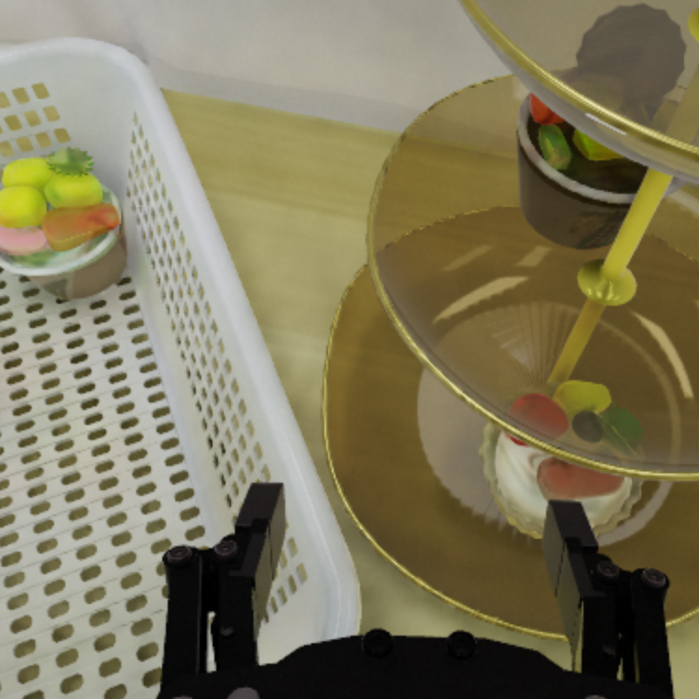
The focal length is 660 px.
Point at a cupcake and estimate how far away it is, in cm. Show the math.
Pixel: (56, 219)
Edges: (34, 158), (73, 298)
Size in the image = √((73 − 34)² + (298 − 158)²) = 145 px
Actual size ≈ 7.3 cm
Distance from the camera = focal length × actual size ÷ size in the image = 660 × 7.3 ÷ 145 = 33.2 cm
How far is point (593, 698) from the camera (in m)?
0.114
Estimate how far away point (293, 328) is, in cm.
37.8
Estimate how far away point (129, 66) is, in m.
0.328
